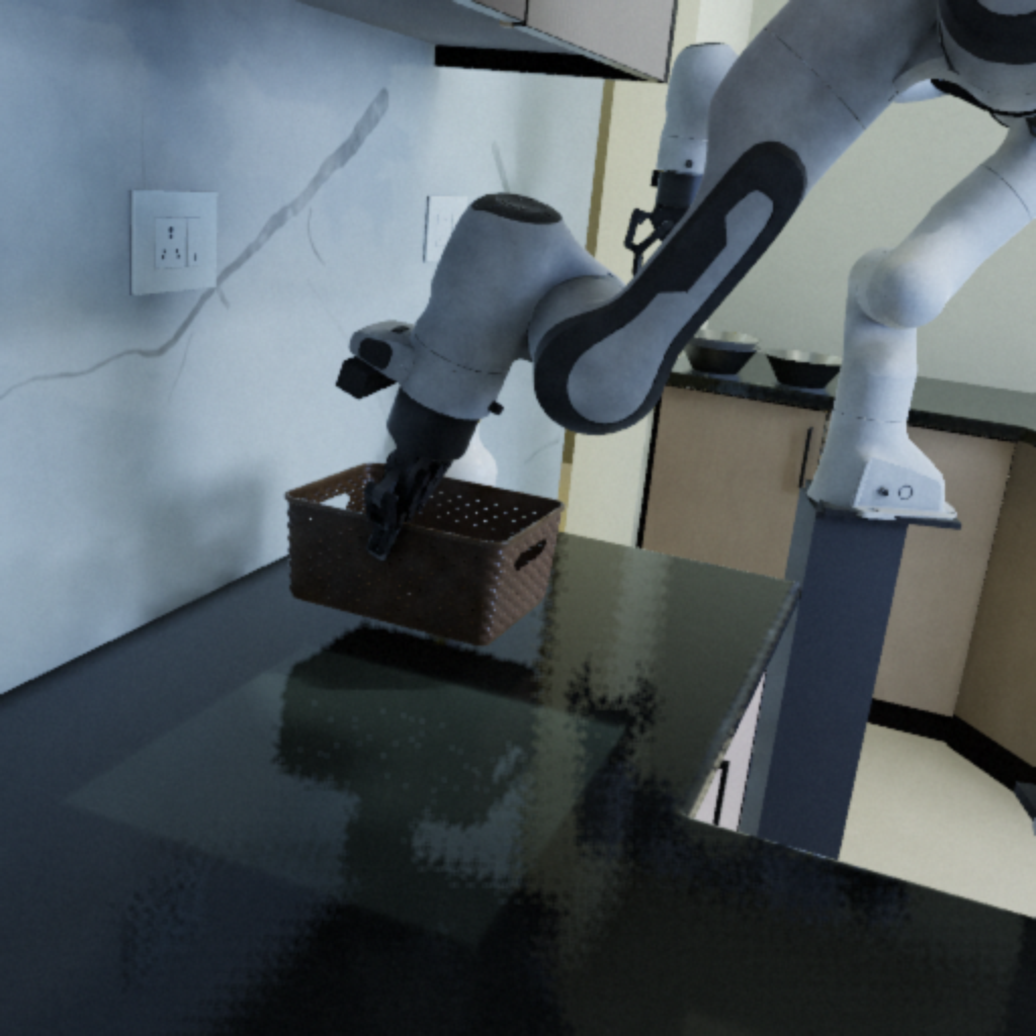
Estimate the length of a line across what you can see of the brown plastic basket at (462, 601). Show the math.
Real size ≈ 26.5 cm
Opposite edges: (287, 524), (548, 579)
Size in the image = √((548 - 287)² + (579 - 524)²) = 267 px
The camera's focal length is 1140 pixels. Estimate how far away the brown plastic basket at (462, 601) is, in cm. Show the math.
Distance from the camera = focal length × real size / size in the image = 1140 × 26.5 / 267 = 113.1 cm
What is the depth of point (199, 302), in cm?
110.4
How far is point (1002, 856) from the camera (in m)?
2.47
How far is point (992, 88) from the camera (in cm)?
80.6
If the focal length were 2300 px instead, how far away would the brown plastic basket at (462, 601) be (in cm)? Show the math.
Distance from the camera = focal length × real size / size in the image = 2300 × 26.5 / 267 = 228.3 cm
